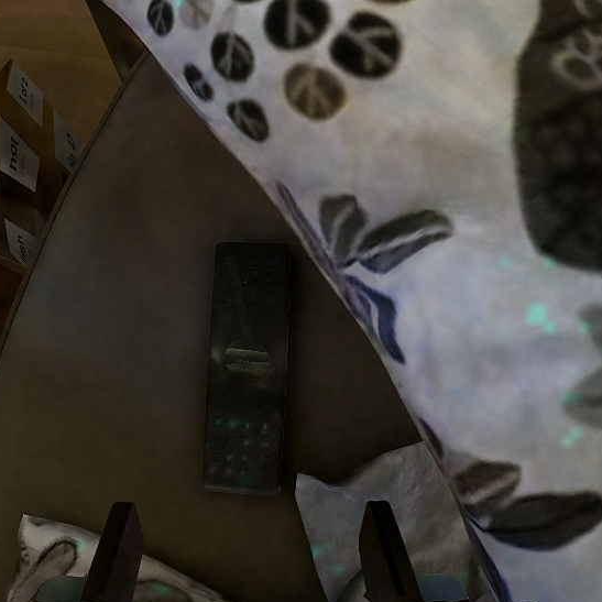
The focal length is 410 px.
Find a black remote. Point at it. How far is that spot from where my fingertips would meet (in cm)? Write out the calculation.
Where the fingertips would meet: pixel (252, 511), depth ~ 11.8 cm
Black remote: pixel (247, 283), depth ~ 27.4 cm
Ahead = object depth - fingertip depth = 27.4 - 11.8 = 15.6 cm
Right of the fingertips ~ -0.2 cm
Down from the fingertips ~ -8.2 cm
Straight-line distance = sqrt(ahead**2 + right**2 + down**2) = sqrt(15.6**2 + (-0.2)**2 + (-8.2)**2) = 17.6 cm
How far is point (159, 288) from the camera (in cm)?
30.3
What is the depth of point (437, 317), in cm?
11.9
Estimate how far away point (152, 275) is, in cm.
30.5
